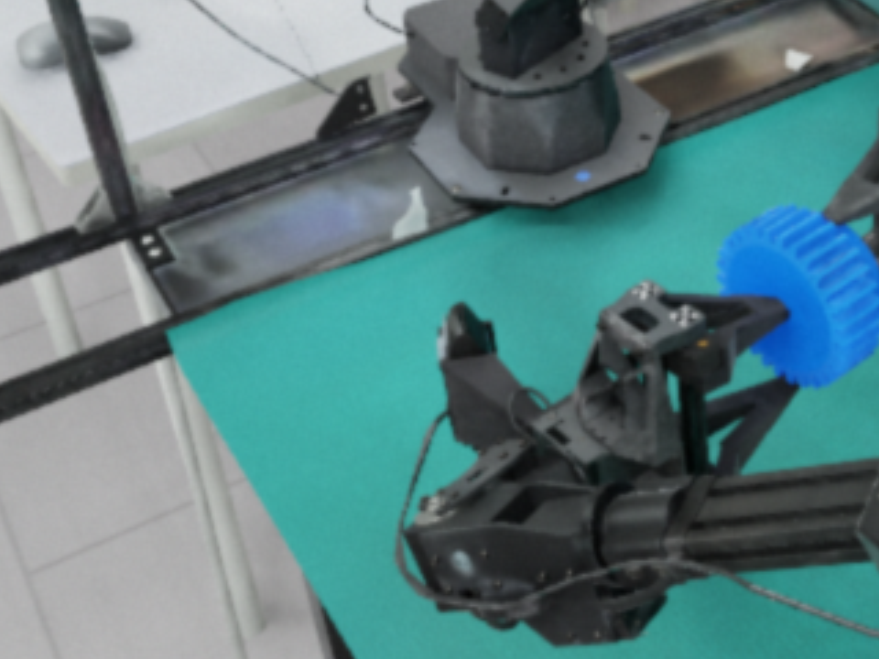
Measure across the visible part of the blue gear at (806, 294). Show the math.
Actual size ≈ 9.4 cm
Endpoints: (760, 217), (851, 368)
Apparent size = √((851 - 760)² + (368 - 217)²) = 176 px
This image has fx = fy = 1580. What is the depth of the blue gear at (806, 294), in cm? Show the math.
Depth = focal length × actual size / apparent size = 1580 × 9.4 / 176 = 84.4 cm
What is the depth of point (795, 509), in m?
0.644
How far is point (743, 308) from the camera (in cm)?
84.9
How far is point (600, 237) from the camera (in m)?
1.268
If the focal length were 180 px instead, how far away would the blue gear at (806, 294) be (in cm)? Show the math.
Depth = focal length × actual size / apparent size = 180 × 9.4 / 176 = 9.6 cm
